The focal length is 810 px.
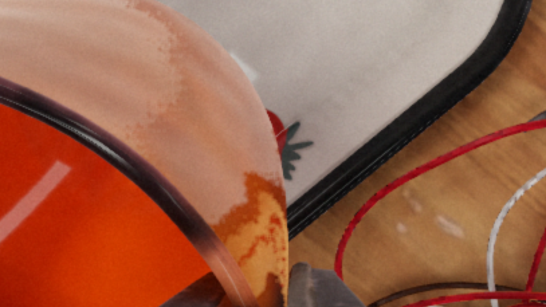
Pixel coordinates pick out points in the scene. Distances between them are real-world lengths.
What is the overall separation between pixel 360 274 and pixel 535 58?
0.08 m

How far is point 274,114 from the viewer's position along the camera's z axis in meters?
0.23

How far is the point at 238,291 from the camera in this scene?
0.09 metres

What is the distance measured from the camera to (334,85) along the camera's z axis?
0.759 ft

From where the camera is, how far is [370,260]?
0.23m

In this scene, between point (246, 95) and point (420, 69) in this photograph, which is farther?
point (420, 69)

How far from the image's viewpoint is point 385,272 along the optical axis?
23.2 centimetres

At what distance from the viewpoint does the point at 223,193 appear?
3.81 inches

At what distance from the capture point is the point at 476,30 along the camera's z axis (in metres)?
0.22

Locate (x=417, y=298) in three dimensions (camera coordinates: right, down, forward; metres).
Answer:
(0.041, 0.041, 0.230)

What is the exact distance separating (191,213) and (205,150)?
0.068 feet

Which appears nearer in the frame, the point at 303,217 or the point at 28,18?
the point at 28,18

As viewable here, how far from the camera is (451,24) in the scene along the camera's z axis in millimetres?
224

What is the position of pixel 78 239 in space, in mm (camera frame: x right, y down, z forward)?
(-40, 18, 171)

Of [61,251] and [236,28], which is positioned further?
[236,28]

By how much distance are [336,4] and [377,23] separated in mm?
13

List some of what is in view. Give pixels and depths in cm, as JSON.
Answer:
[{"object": "red cable", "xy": [522, 295], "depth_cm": 20.5}, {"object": "brown cable", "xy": [458, 284], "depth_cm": 22.7}]

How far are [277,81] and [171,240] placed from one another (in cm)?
7.7
